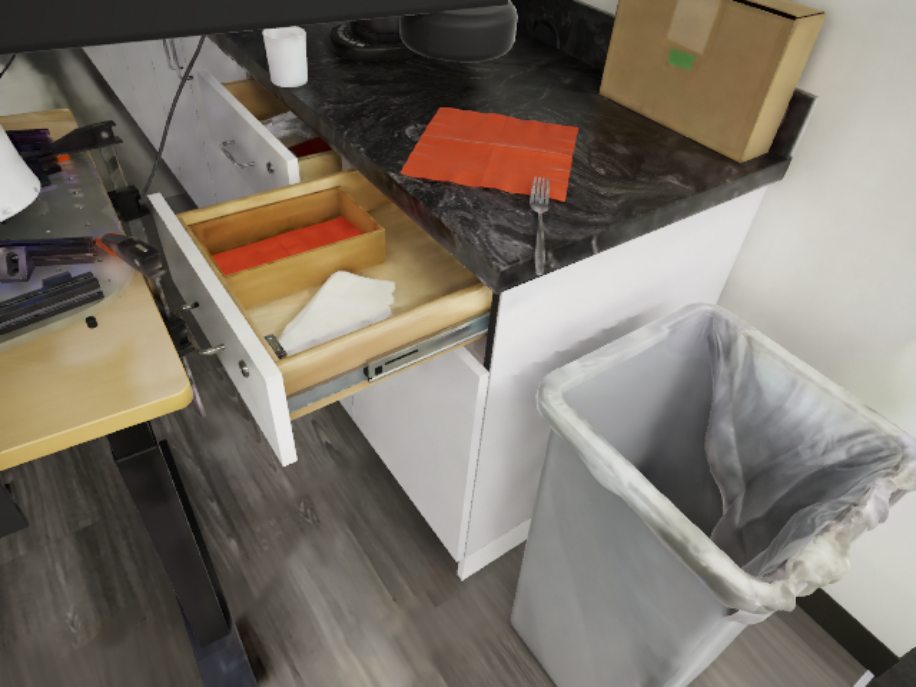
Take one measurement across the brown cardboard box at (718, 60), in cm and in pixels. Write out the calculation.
Actual size ≈ 32.8 cm
Edge pixels: (615, 17), (792, 92)
Apparent size = sqrt((792 - 615)^2 + (92 - 17)^2) = 192 px
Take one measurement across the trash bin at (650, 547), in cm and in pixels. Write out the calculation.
Actual size ≈ 38.5 cm
Edge pixels: (591, 352), (770, 613)
Apparent size = sqrt((770 - 591)^2 + (613 - 352)^2) = 316 px
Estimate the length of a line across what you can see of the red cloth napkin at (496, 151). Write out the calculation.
Actual size ≈ 24.2 cm
Edge pixels: (419, 139), (570, 164)
Apparent size = sqrt((570 - 419)^2 + (164 - 139)^2) = 153 px
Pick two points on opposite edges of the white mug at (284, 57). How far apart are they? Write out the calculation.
Actual size ≈ 6.5 cm
Edge pixels: (267, 58), (306, 56)
Apparent size = sqrt((306 - 267)^2 + (58 - 56)^2) = 39 px
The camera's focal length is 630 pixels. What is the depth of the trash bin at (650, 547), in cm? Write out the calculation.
Distance from the camera = focal length * actual size / apparent size = 630 * 38.5 / 316 = 76.8 cm
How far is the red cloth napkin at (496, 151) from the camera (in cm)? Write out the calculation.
Distance from the camera = focal length * actual size / apparent size = 630 * 24.2 / 153 = 99.6 cm
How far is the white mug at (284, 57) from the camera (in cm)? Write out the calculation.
Distance from the camera = focal length * actual size / apparent size = 630 * 6.5 / 39 = 105.0 cm
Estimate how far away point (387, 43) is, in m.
1.246
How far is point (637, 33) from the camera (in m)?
1.088
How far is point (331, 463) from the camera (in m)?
1.587
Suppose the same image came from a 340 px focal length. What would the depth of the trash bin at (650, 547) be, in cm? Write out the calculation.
Distance from the camera = focal length * actual size / apparent size = 340 * 38.5 / 316 = 41.4 cm
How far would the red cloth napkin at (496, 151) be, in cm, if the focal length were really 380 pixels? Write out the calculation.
Distance from the camera = focal length * actual size / apparent size = 380 * 24.2 / 153 = 60.1 cm
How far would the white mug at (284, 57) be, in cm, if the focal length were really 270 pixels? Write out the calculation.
Distance from the camera = focal length * actual size / apparent size = 270 * 6.5 / 39 = 45.0 cm
